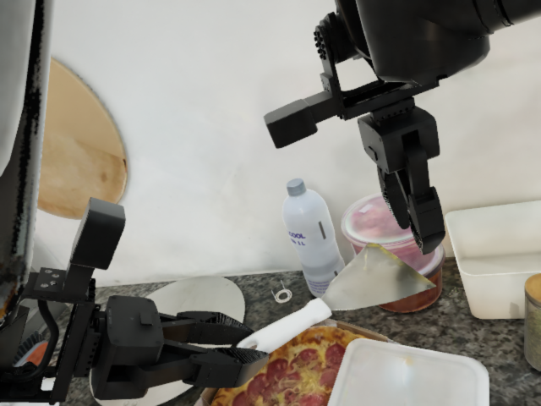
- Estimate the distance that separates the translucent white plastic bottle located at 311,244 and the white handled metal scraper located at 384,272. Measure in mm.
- 180 mm.
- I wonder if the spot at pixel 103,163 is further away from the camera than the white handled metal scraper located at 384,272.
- Yes.
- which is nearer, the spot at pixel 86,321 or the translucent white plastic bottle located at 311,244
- The spot at pixel 86,321.
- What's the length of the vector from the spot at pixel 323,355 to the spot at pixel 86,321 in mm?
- 392 mm.
